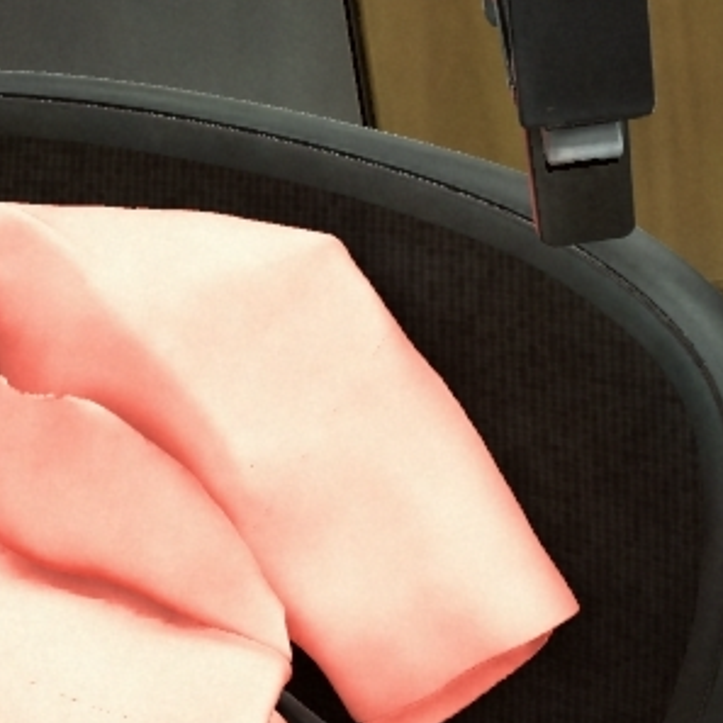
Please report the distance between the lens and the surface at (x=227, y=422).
about 71.7 cm
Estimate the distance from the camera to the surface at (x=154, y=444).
about 72.5 cm
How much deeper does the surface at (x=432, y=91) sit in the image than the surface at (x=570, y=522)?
about 125.9 cm
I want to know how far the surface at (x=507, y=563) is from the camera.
about 73.3 cm
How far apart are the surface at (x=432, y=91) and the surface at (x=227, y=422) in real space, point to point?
about 131.0 cm
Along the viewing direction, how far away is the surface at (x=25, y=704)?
about 68.4 cm
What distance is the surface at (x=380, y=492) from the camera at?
about 73.0 cm
